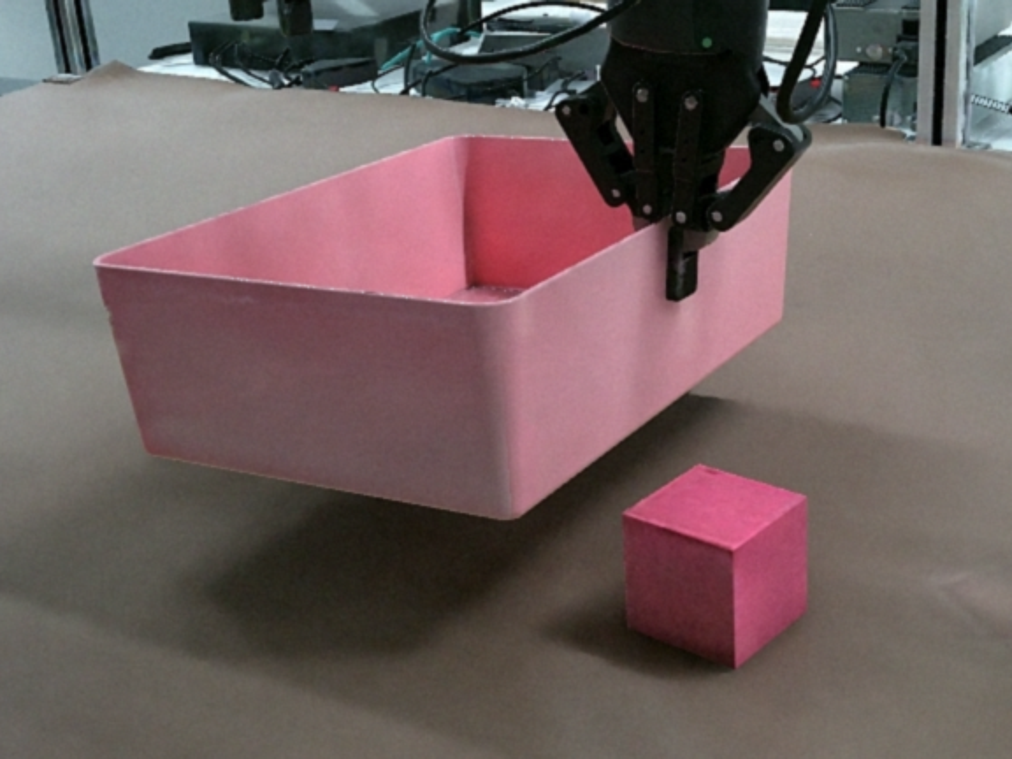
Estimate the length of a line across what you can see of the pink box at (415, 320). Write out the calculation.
Physical size ≈ 34.1 cm
Edges: (103, 300), (751, 343)
Apparent size = √((751 - 103)² + (343 - 300)²) = 649 px
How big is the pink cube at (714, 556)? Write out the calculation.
Physical size ≈ 9.1 cm
Edges: (714, 469), (714, 662)
Apparent size = 662 - 469 = 193 px
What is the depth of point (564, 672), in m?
0.678
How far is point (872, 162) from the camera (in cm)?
140.8
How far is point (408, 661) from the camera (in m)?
0.692
